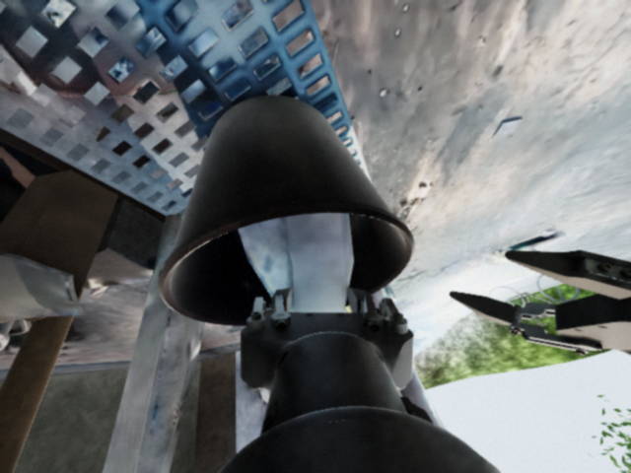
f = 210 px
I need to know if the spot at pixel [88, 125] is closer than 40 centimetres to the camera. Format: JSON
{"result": true}

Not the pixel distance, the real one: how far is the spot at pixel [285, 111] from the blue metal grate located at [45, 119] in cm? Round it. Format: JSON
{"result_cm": 22}

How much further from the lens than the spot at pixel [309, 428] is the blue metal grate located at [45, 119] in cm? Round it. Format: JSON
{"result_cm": 16}

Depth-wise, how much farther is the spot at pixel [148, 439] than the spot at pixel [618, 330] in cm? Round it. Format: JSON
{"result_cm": 8}

